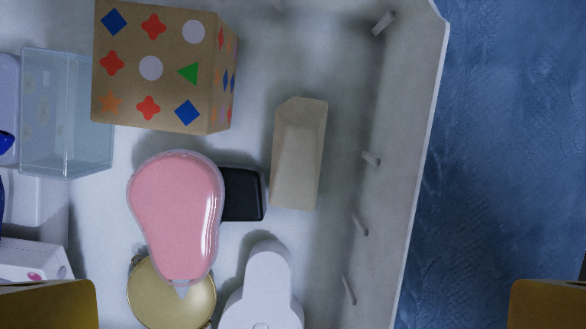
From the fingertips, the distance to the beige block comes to 11.1 cm.
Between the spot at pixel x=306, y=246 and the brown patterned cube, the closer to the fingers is the brown patterned cube.
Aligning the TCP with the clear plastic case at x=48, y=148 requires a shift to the left.
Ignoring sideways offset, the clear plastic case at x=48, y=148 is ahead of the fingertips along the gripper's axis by 11.3 cm.
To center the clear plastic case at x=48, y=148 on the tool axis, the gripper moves 12.4 cm left and 1.8 cm up.
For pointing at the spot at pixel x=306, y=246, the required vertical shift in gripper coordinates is down.
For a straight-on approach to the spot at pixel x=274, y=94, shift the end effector 1.3 cm left and 4.5 cm up.
